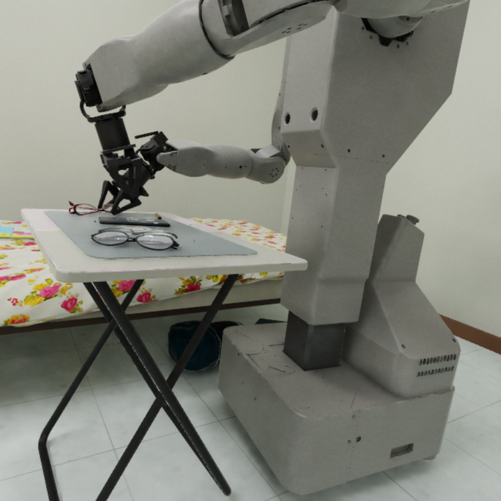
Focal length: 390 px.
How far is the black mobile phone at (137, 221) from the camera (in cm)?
82.9
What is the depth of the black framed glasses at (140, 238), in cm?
64.5
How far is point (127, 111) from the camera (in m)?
2.574
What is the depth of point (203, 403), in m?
1.258
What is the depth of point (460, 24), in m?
0.955
